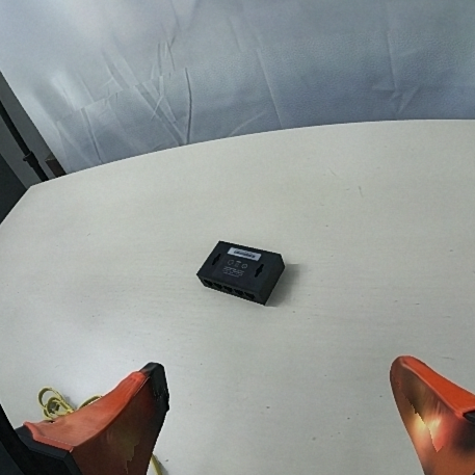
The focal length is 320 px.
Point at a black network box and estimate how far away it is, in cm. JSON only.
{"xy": [247, 280], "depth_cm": 32.7}
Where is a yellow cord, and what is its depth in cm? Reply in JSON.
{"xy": [63, 402], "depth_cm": 27.8}
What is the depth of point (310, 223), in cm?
38.9
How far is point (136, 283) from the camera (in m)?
0.401
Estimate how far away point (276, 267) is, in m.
0.338
